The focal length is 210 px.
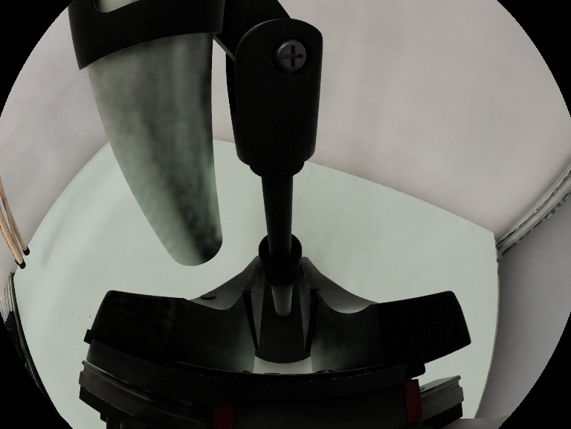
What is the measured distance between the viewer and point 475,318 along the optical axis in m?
0.185

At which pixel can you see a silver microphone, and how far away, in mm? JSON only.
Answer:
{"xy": [165, 124], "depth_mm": 32}

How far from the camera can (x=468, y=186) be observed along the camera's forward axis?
0.825 ft

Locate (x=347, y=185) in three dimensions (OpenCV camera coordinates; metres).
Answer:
(0.103, -0.047, 0.332)

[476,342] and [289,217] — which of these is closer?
[289,217]

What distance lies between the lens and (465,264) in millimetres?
235

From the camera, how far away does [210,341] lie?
41 mm

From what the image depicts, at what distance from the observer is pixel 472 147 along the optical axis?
0.204 m

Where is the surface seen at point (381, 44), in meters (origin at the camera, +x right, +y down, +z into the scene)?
(0.116, -0.205, 0.172)

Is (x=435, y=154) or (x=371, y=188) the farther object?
(x=371, y=188)

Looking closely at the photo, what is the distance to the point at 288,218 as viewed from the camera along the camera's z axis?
8.7cm

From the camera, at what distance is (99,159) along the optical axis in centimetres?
45.7

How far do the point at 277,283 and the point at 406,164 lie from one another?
0.292 metres

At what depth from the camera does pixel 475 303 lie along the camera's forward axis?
0.648ft

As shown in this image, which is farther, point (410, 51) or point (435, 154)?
point (435, 154)

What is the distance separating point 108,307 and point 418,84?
31.8cm

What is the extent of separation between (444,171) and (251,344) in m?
0.349

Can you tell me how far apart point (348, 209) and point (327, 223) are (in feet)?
0.139
